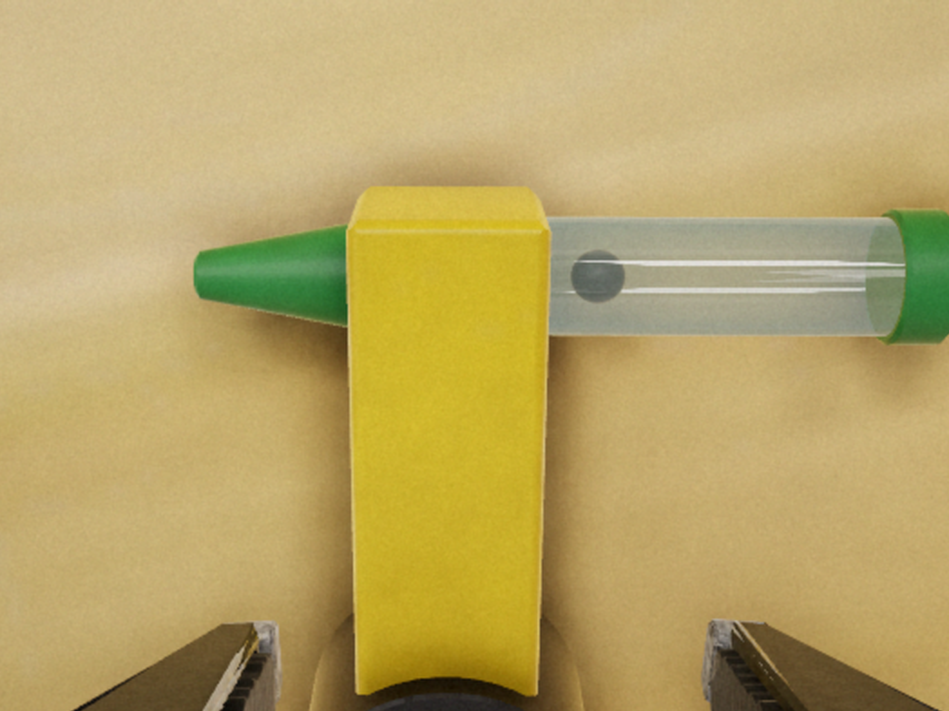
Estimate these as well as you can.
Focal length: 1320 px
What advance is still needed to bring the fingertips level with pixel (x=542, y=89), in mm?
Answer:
33
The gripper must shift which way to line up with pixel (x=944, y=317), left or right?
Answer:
right
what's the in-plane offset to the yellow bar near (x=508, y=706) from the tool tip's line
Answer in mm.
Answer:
right by 2, down by 11
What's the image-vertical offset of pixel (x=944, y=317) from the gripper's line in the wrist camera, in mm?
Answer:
up by 17
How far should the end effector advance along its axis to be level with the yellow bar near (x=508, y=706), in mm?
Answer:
6
